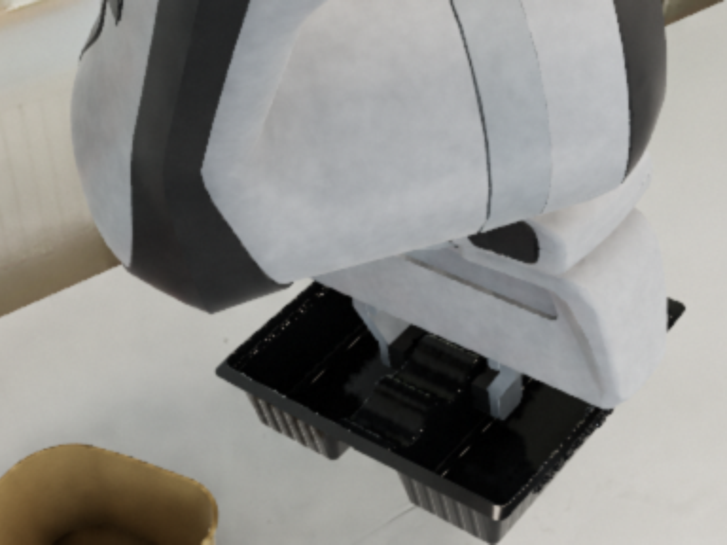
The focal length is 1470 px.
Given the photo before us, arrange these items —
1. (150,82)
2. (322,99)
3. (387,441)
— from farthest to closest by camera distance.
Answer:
(387,441) → (322,99) → (150,82)

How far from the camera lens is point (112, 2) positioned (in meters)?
0.36

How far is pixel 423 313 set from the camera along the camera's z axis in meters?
0.62

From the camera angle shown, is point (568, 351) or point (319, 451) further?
point (319, 451)

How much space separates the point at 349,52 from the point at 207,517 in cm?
34.0

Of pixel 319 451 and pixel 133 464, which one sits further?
pixel 133 464

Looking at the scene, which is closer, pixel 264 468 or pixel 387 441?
pixel 387 441

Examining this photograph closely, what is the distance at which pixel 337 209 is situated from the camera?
1.367 feet

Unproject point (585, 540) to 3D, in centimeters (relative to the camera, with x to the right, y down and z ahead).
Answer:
(10.8, 13.0, 71.1)

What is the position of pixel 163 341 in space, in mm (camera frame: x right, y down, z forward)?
(-117, 40, 856)

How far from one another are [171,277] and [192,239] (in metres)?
0.02

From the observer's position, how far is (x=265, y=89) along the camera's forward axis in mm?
344

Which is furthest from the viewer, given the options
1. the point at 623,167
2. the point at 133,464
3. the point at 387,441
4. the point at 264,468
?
the point at 264,468

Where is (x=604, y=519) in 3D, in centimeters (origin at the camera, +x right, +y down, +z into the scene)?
(11.9, 12.1, 72.0)

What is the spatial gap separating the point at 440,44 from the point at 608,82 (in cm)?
5.0

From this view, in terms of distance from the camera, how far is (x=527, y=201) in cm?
44.0

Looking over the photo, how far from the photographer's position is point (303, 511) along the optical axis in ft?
2.44

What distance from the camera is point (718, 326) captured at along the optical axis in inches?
32.17

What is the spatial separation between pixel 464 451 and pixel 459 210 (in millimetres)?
238

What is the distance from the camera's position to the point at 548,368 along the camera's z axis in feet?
1.91

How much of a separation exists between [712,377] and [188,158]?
1.588 ft

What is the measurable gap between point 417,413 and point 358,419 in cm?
2.6

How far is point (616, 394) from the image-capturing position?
0.56m
